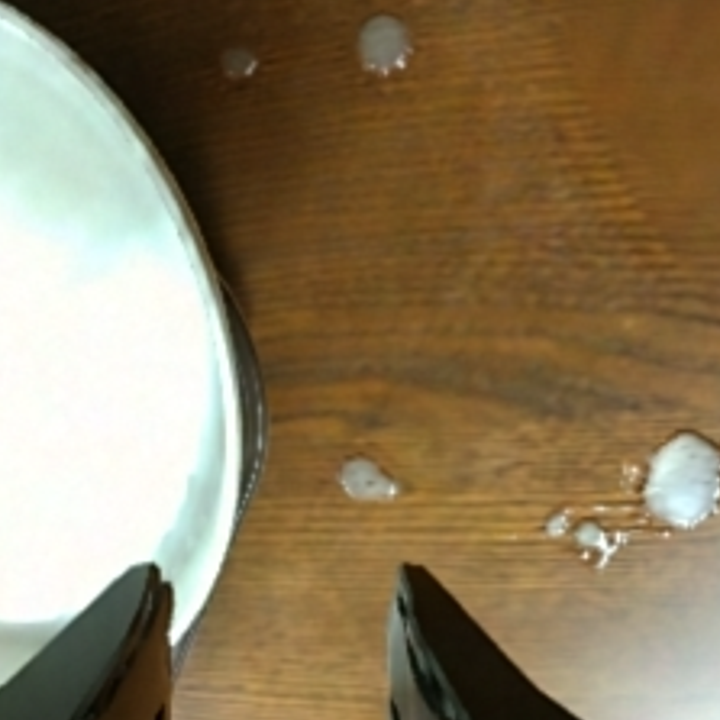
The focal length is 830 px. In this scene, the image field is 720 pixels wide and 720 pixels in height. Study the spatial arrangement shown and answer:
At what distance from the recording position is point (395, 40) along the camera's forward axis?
164 millimetres

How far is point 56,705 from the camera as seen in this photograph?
0.201ft

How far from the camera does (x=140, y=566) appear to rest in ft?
0.309

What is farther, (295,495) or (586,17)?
(295,495)

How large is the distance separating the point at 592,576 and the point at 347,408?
6.8cm

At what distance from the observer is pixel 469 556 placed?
185mm

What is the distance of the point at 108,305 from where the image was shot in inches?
6.69

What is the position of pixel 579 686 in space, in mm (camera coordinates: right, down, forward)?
(55, 78, 186)

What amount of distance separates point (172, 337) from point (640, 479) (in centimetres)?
10.5

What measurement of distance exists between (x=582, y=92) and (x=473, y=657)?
12.5 centimetres

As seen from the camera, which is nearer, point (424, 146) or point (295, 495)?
point (424, 146)

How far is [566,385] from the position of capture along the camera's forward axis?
17.3 cm

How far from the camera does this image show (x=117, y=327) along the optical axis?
17.1 cm

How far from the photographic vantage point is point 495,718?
0.061 m

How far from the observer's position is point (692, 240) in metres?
0.161

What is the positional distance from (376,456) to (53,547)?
3.41 inches

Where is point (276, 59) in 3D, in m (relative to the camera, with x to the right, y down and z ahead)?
(-0.017, -0.065, 0.171)

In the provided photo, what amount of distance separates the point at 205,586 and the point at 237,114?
0.101m

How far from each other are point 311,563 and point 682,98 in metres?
0.134

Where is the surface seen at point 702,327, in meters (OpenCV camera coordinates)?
(0.072, -0.008, 0.164)
